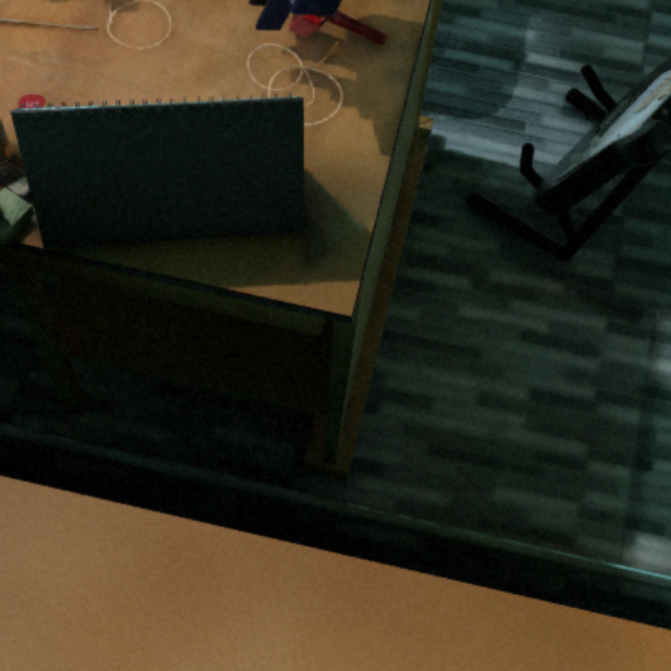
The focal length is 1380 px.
What's the z-distance of the point at (196, 134) from the camera?
Answer: 1.2 m
distance the point at (595, 104) and the desk calendar seen at (252, 169)
Answer: 1.0 m
Which object has the greater depth, the desk calendar seen at (252, 169) or the point at (608, 139)?
Answer: the point at (608, 139)
please estimate depth for the black floor stand seen at (613, 203)
Answer: 1.9 m
Pick the farther one: the point at (595, 104) or the point at (212, 175).
Answer: the point at (595, 104)
Could you estimate how far the point at (65, 206) is from the camera?
Answer: 1.3 m
